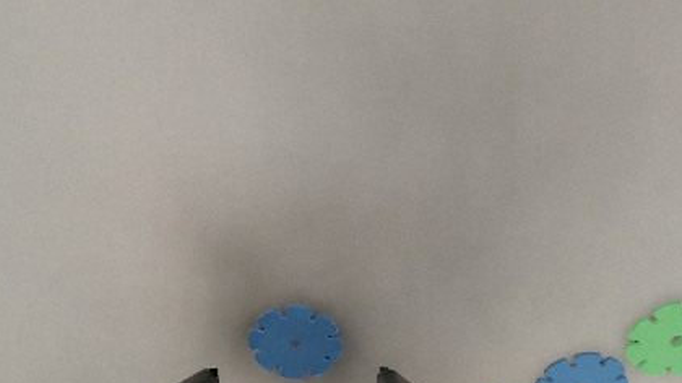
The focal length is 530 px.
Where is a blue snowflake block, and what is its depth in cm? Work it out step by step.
Pixel: (276, 348)
Endpoints: (248, 341), (341, 341)
Apparent span = 341 - 248 = 93 px
Physical span ≈ 3.3 cm
Distance = focal length * physical span / apparent span = 530 * 3.3 / 93 = 18.8 cm
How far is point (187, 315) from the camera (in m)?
0.19
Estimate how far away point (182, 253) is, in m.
0.17
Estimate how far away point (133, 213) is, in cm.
16.5
